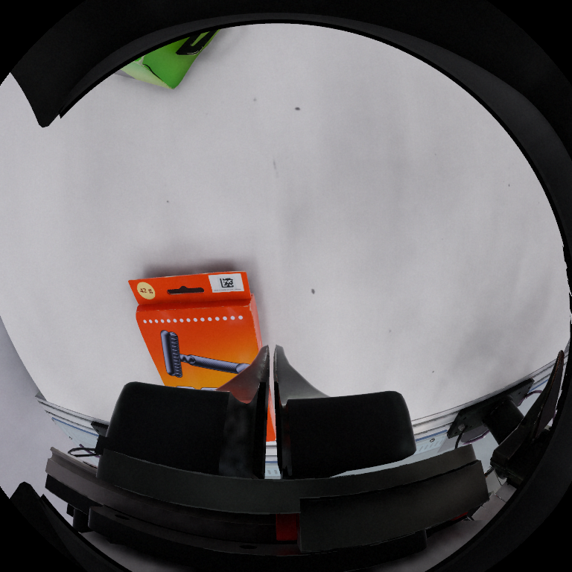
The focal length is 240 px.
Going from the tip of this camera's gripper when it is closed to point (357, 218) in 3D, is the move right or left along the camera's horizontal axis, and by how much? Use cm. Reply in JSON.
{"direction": "right", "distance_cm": 6.3}

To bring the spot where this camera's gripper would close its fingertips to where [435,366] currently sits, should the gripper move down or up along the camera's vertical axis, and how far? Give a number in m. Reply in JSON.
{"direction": "down", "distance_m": 0.055}

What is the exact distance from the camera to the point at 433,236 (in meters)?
0.17

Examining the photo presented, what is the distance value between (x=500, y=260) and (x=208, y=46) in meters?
0.33

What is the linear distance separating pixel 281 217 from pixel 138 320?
0.464ft

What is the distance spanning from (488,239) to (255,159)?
222mm

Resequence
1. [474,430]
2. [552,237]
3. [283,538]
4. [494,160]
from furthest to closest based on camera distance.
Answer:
[474,430] > [552,237] > [494,160] > [283,538]

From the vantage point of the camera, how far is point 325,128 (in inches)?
5.64

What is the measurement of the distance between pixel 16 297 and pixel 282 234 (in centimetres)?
40.0

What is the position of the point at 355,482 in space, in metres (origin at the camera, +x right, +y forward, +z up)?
(0.009, 0.022, -0.025)

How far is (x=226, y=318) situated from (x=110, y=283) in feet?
0.41

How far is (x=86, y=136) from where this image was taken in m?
0.13

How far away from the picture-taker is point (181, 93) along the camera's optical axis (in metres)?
0.13

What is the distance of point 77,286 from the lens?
0.611ft

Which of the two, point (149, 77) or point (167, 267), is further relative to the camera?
point (167, 267)

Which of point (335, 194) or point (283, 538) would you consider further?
point (335, 194)

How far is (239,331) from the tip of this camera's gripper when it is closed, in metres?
0.04

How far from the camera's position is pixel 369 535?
17 mm

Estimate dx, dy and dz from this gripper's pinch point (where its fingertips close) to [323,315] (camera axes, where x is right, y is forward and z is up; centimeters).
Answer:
(4.1, 5.7, 1.1)

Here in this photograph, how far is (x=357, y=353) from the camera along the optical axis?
0.21 m

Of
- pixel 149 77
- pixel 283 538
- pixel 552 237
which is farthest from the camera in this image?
pixel 552 237

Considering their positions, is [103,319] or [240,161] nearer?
[240,161]

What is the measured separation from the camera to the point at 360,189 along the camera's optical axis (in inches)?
6.29

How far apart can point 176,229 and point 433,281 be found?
220mm

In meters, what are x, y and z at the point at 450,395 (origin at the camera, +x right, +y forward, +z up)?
(0.221, 0.248, -0.147)

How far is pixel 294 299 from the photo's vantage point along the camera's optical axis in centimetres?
19.2

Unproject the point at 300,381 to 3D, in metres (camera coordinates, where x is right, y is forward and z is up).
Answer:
(0.006, 0.087, -0.036)
